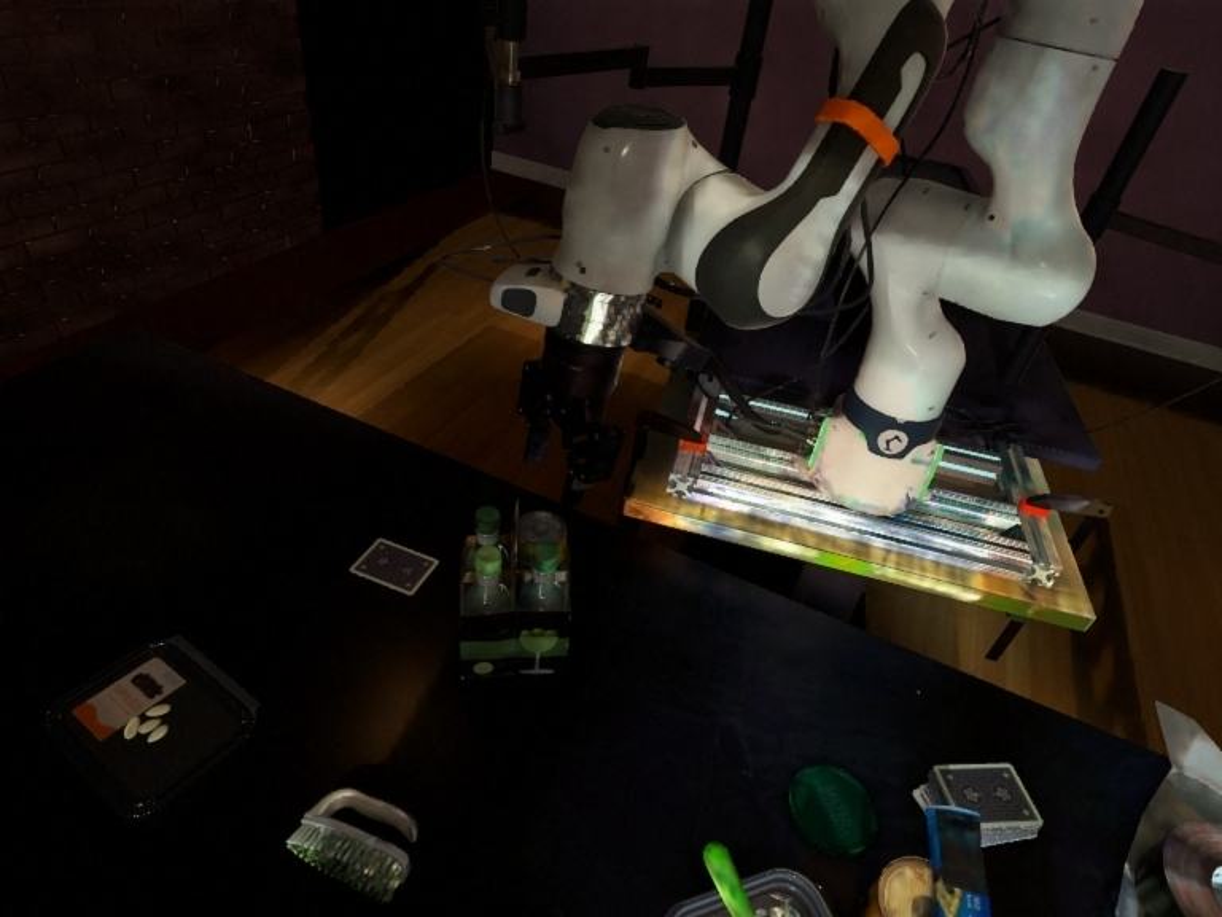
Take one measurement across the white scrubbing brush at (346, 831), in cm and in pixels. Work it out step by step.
Actual size: about 10.4 cm
Edges: (309, 810), (410, 867)
Size in pixels = sqrt((410 - 309)^2 + (867 - 810)^2) = 116 px
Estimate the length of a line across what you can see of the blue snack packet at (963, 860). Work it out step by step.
Actual size: about 4.5 cm
Edges: (931, 864), (983, 858)
Size in pixels = sqrt((983 - 931)^2 + (864 - 858)^2) = 52 px
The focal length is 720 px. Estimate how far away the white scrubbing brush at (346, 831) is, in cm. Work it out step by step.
Distance from the camera = focal length * actual size / size in pixels = 720 * 10.4 / 116 = 64.6 cm
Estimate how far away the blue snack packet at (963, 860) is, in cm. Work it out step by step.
Distance from the camera = focal length * actual size / size in pixels = 720 * 4.5 / 52 = 62.3 cm
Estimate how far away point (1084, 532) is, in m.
0.98
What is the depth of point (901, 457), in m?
0.89
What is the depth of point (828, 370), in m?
1.24
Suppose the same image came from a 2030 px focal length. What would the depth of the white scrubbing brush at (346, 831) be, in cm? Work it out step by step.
Distance from the camera = focal length * actual size / size in pixels = 2030 * 10.4 / 116 = 182.0 cm
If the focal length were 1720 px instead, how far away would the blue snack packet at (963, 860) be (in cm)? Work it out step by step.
Distance from the camera = focal length * actual size / size in pixels = 1720 * 4.5 / 52 = 148.8 cm
